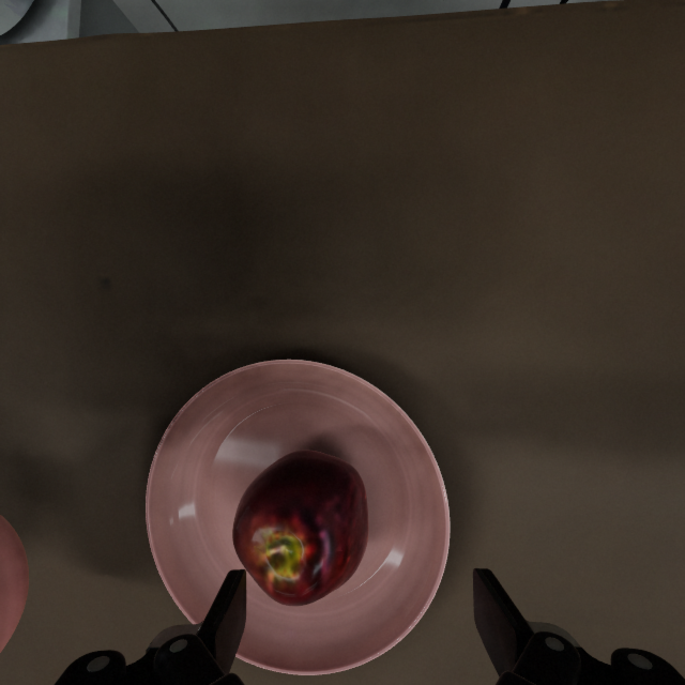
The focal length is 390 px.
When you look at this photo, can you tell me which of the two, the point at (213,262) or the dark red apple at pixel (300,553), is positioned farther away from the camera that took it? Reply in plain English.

The point at (213,262), I'd say.

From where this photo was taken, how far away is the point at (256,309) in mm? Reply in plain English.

Estimated at 281 millimeters.

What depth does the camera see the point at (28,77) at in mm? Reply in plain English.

Roughly 312 millimeters.

